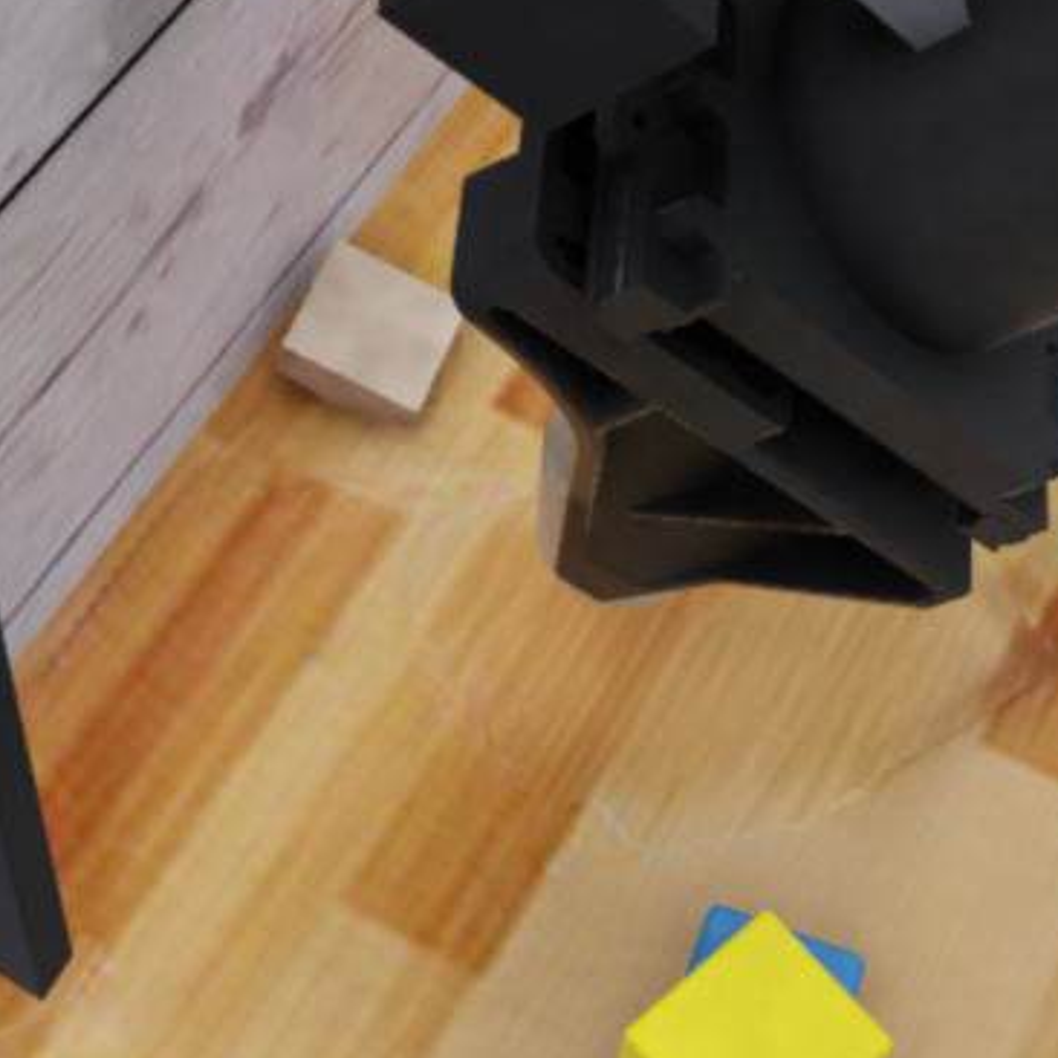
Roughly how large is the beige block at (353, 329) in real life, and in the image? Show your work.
Real size ≈ 3.1 cm
Edge pixels: (303, 305), (436, 371)
Apparent size = √((436 − 303)² + (371 − 305)²) = 148 px
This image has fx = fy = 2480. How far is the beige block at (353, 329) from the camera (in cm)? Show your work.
Distance from the camera = focal length × real size / apparent size = 2480 × 3.1 / 148 = 51.9 cm
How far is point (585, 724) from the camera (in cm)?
49.1
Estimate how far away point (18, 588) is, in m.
0.47
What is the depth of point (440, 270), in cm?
54.4
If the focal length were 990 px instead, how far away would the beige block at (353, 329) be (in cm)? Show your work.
Distance from the camera = focal length × real size / apparent size = 990 × 3.1 / 148 = 20.7 cm
